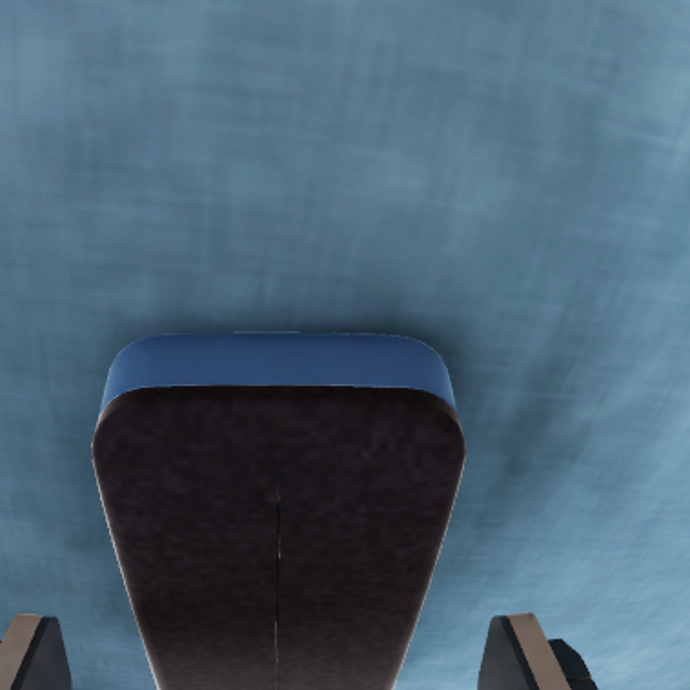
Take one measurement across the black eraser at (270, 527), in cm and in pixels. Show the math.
True size ~ 5.2 cm
Edge pixels: (109, 527), (447, 527)
Apparent size = 447 - 109 = 338 px
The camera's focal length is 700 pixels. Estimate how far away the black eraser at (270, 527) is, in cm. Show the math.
Distance from the camera = focal length * true size / apparent size = 700 * 5.2 / 338 = 10.8 cm
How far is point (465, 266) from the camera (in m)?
0.10
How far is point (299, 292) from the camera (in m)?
0.10
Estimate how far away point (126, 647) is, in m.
0.17
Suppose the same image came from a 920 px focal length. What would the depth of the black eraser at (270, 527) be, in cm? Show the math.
Distance from the camera = focal length * true size / apparent size = 920 * 5.2 / 338 = 14.2 cm
